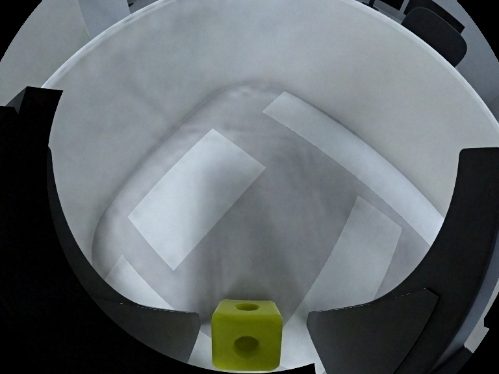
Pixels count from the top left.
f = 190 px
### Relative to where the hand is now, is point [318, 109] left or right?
right

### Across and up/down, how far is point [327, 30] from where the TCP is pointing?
right 5.2 cm / up 18.8 cm

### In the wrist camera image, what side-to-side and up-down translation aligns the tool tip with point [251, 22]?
left 0.1 cm / up 19.7 cm

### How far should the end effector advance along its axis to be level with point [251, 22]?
2.3 cm

